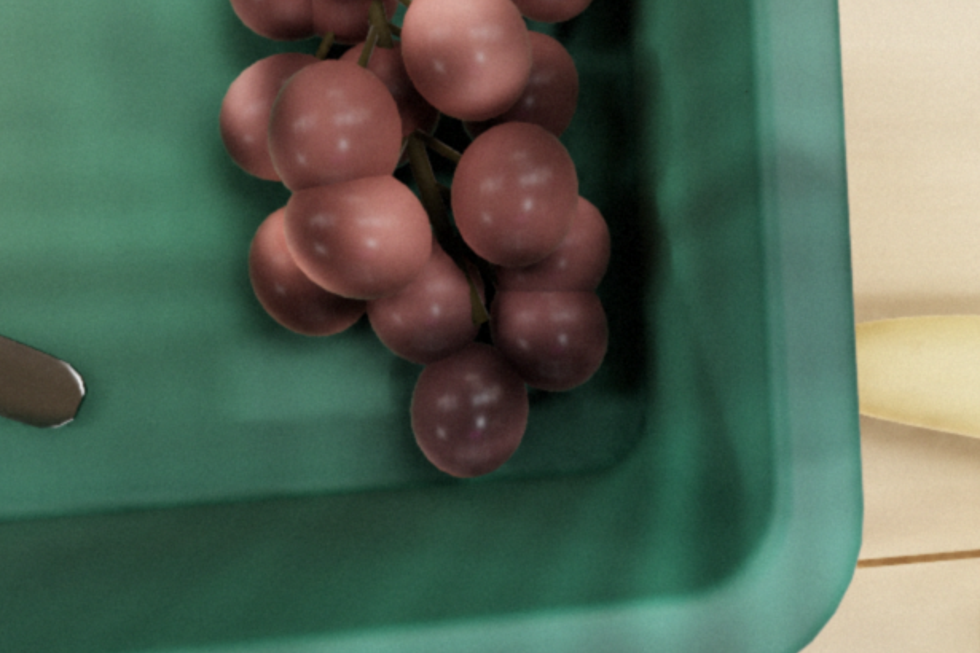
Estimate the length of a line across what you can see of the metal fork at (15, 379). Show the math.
Actual span ≈ 1.4 cm
Edges: (3, 416), (27, 345)
Span in pixels = √((27 - 3)² + (416 - 345)²) = 75 px
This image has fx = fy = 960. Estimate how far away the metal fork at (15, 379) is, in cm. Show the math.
Distance from the camera = focal length · actual span / span in pixels = 960 · 1.4 / 75 = 17.9 cm
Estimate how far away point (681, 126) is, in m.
0.17
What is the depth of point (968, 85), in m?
0.22
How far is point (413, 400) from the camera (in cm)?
18.5
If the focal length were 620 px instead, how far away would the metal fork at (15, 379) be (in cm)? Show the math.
Distance from the camera = focal length · actual span / span in pixels = 620 · 1.4 / 75 = 11.6 cm
